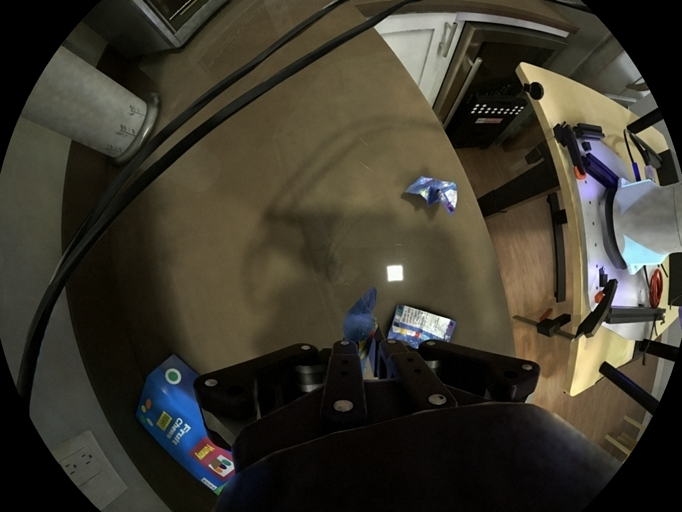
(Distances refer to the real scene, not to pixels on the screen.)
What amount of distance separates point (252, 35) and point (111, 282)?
1.772 feet

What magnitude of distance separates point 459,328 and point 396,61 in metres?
0.39

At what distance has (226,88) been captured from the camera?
0.07m

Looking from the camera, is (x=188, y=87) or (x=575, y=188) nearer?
(x=575, y=188)

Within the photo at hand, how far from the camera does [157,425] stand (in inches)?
9.44

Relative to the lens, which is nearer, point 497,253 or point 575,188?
point 575,188

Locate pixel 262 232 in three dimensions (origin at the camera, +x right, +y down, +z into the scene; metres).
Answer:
(-0.095, -0.028, 0.284)

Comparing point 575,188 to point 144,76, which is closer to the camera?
point 575,188

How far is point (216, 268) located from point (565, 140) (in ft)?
2.00

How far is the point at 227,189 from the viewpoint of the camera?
0.29 m

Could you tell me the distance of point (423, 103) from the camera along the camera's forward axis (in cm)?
27.1

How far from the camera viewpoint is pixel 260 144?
290mm

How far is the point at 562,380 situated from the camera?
101.7 centimetres

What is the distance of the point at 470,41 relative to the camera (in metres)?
0.41

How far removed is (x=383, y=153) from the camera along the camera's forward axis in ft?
0.90

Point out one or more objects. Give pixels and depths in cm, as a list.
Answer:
- blue wrapper (446, 194): 21.9 cm
- white paper towel roll (113, 124): 24.2 cm
- paper towel holder (147, 124): 30.3 cm
- black panel (473, 132): 93.4 cm

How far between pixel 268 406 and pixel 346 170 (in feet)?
0.84

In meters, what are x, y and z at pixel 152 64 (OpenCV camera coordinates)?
(-0.474, -0.481, 0.335)
